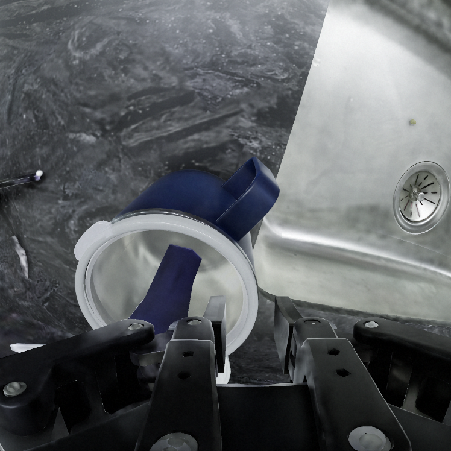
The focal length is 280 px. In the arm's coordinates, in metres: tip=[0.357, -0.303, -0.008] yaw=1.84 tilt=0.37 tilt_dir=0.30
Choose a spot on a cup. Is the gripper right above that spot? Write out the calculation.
Cup: at (240, 193)
Going straight down, the gripper lands at: (249, 308)
Gap right in the picture ~ -0.004 m
Gap up in the picture ~ 0.039 m
Picture right, in the arm's axes = (cos(yaw), sin(yaw)) = (cos(1.84), sin(1.84)) = (-0.266, 0.964)
Picture up, in the arm's axes = (-sin(yaw), cos(yaw)) = (-0.964, -0.266)
Move = gap right * picture right + gap up * picture up = -0.004 * (-0.266, 0.964) + 0.039 * (-0.964, -0.266) = (-0.037, -0.014) m
New position = tip + move = (0.357, -0.303) + (-0.037, -0.014) = (0.320, -0.317) m
Length of the move = sqrt((-0.037)**2 + (-0.014)**2) = 0.040 m
Lined up (within 0.02 m)? 0.040 >= 0.02, so no
